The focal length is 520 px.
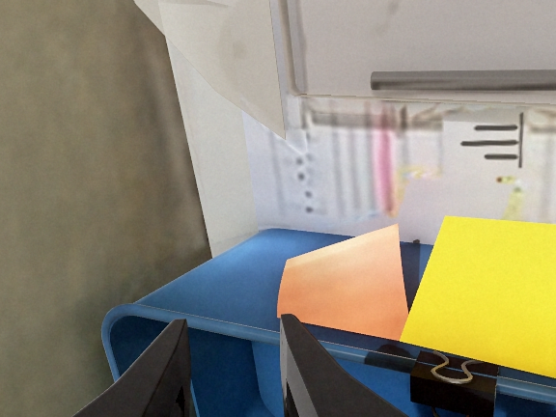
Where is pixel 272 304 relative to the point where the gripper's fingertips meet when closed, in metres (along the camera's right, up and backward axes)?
(0.008, -0.008, -0.083)

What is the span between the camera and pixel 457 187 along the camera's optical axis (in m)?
0.227

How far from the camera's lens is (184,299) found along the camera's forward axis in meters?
0.210

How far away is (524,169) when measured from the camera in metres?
0.212

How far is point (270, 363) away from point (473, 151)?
6.90 inches

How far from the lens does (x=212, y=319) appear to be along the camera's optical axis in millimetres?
189

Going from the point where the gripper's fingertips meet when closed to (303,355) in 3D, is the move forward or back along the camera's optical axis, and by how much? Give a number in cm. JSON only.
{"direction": "back", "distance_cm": 2.8}

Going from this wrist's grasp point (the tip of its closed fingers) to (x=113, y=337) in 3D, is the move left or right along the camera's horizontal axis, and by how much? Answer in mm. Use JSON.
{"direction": "left", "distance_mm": 60}

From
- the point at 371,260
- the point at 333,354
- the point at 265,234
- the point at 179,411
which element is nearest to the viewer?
the point at 179,411

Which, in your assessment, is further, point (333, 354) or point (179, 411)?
point (333, 354)

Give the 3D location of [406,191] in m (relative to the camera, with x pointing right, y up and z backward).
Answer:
(0.059, 0.008, -0.238)

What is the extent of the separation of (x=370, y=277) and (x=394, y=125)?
0.072 metres

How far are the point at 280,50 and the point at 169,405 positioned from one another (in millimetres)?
182

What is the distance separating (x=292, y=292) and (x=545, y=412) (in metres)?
0.146

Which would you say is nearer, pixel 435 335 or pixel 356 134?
pixel 435 335

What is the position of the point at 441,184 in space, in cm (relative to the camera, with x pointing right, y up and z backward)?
(7.3, 1.1, -23.0)

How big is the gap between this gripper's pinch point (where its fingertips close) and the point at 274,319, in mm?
73

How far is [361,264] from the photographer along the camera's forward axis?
204 millimetres

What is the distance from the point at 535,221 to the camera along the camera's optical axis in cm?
21.9

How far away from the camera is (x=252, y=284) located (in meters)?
0.218

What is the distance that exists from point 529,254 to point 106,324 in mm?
161

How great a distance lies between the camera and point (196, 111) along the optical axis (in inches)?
10.67

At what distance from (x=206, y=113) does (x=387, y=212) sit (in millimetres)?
106

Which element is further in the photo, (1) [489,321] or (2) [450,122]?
(2) [450,122]

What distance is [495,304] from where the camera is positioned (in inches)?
5.65

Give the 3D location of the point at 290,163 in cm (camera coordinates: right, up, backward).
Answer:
(0.6, 2.2, -25.9)

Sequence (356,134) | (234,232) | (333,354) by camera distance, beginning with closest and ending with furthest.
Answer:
(333,354)
(356,134)
(234,232)
